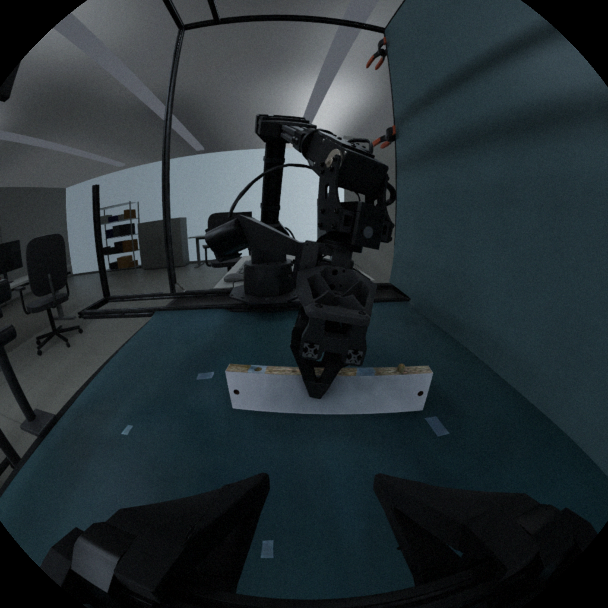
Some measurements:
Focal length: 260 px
larger camera distance the surface at (477,82) or the surface at (123,316)	the surface at (123,316)
the wooden board near (380,389) depth estimate	25.1 cm
the surface at (160,308) farther than the surface at (485,98) by	33.1 cm
farther from camera (the surface at (274,212) vs the surface at (186,440))	the surface at (274,212)
